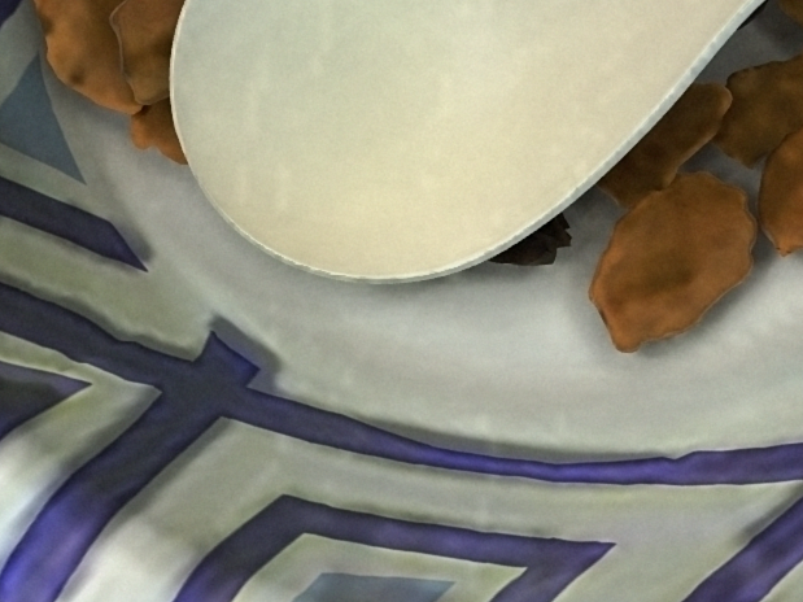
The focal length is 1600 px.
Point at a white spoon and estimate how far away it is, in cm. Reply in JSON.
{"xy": [419, 61], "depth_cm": 14.2}
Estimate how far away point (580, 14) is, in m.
0.14
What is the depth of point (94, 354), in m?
0.13
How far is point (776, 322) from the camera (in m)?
0.15
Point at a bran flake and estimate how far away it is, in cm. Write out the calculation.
Position in the image: (641, 302)
Edges: (603, 321), (743, 189)
Apparent size = sqrt((743 - 603)^2 + (321 - 189)^2) = 192 px
Actual size: about 1.7 cm
Distance = focal length * actual size / apparent size = 1600 * 1.7 / 192 = 14.2 cm
